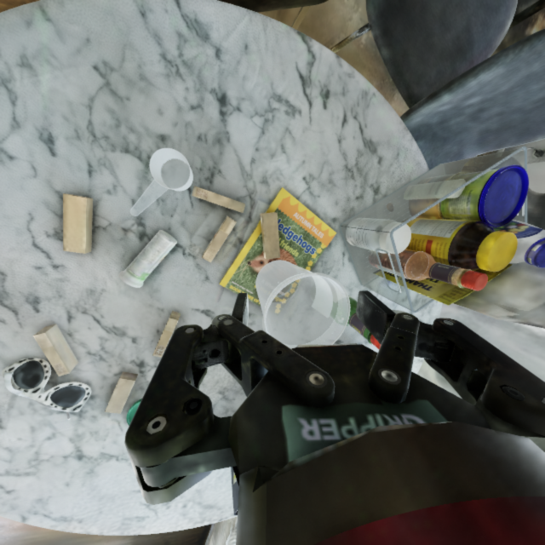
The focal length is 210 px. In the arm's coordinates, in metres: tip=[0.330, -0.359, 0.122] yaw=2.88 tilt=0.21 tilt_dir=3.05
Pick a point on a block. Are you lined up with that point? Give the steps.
Block: at (75, 205)
Where the gripper would land: (256, 251)
Error right in the picture ≈ -0.238 m
Error up in the picture ≈ 0.073 m
Picture right, in the arm's axes = (cos(yaw), sin(yaw)) = (cos(2.88), sin(2.88)) = (-0.966, 0.259)
Picture up, in the arm's axes = (-sin(yaw), cos(yaw)) = (-0.259, -0.966)
Move = error right * picture right + error up * picture up = -0.238 * (-0.966, 0.259) + 0.073 * (-0.259, -0.966) = (0.211, -0.132) m
Target = tip + move = (0.330, -0.359) + (0.211, -0.132) = (0.541, -0.491) m
Distance to move = sqrt(0.211^2 + (-0.132)^2) = 0.249 m
Lined up (within 0.02 m)? 0.249 >= 0.02, so no
